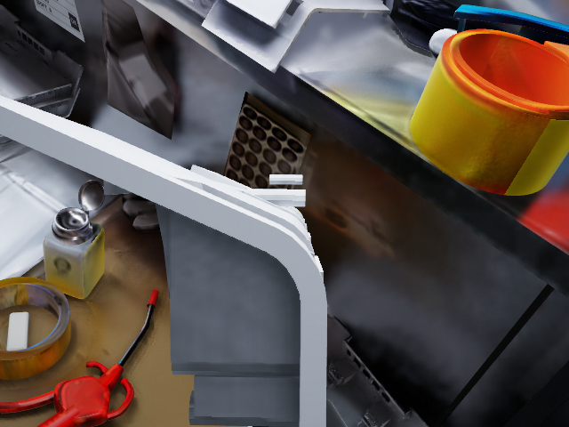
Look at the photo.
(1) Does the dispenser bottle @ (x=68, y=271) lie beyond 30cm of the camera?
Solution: yes
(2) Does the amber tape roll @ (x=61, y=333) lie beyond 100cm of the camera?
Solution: no
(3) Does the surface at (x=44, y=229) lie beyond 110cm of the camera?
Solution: no
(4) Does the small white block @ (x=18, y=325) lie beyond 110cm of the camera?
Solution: no
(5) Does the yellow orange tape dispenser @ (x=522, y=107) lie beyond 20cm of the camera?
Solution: yes
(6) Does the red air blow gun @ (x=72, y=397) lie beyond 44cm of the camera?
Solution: yes
